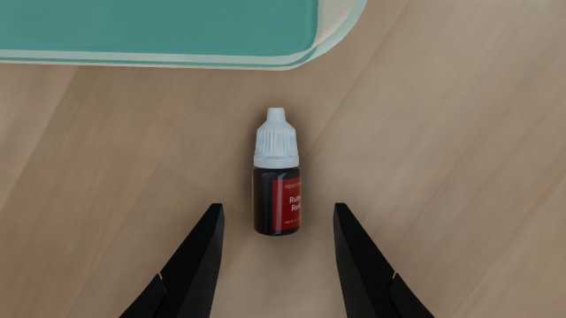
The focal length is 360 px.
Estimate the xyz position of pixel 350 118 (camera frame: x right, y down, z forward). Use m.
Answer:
(0.027, -0.016, 0.142)

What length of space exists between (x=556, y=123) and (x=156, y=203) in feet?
0.54

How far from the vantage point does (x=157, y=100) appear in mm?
143

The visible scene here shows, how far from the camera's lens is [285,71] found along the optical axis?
14.0cm

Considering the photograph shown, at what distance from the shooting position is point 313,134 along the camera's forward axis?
143 mm

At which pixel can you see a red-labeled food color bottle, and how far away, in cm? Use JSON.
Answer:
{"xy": [285, 209], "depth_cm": 13.0}

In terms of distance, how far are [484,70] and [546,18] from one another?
2.8 centimetres

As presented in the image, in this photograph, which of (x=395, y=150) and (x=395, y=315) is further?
(x=395, y=150)

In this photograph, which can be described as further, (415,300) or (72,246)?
(72,246)

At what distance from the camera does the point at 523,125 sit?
5.53 inches

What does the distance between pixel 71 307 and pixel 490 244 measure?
0.18 m

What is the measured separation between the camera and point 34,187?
15.0 centimetres

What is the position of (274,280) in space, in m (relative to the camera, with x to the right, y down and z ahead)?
(-0.004, 0.052, 0.153)

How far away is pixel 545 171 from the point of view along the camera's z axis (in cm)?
14.3

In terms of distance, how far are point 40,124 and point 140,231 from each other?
60 millimetres

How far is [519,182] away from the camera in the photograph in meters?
0.14

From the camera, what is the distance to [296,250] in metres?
0.15
